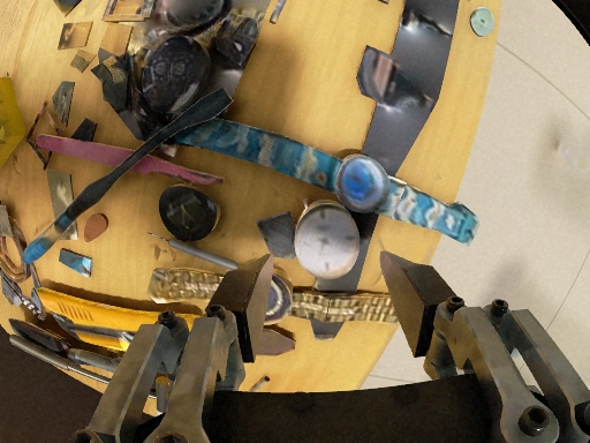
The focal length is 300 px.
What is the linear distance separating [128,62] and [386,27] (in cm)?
14.7

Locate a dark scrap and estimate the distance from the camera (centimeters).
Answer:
(85,129), 14.8 centimeters

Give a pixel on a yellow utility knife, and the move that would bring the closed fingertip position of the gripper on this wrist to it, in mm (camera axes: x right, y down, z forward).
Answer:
(85,316), offset (-169, 53, 34)

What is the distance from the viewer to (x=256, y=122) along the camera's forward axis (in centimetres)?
14.9

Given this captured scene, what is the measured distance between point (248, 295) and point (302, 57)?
0.394 feet

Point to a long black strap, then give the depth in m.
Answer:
(402, 118), 0.142 m

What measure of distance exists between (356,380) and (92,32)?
0.991 ft

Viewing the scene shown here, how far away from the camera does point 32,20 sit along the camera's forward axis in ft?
0.414

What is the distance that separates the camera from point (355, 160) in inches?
5.38

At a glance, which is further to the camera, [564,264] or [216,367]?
[564,264]

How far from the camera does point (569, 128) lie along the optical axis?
0.356 metres

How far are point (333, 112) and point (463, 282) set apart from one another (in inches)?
16.89

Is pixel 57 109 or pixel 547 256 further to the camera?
pixel 547 256

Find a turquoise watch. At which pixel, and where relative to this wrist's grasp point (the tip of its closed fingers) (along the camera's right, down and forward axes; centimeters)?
[231, 139], offset (-4.7, -5.9, 0.5)

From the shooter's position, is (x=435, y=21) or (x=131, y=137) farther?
(x=131, y=137)

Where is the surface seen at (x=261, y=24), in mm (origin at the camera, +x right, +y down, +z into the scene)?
(-18, -103, 132)

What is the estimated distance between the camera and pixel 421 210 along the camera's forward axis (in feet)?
0.499

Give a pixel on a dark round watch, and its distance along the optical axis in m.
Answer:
(190, 223), 0.157 m

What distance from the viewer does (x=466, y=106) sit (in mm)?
141

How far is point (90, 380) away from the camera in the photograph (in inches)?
8.54

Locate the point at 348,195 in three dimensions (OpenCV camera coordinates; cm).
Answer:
(2.6, -1.2, 14.1)

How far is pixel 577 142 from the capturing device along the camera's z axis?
0.361 metres
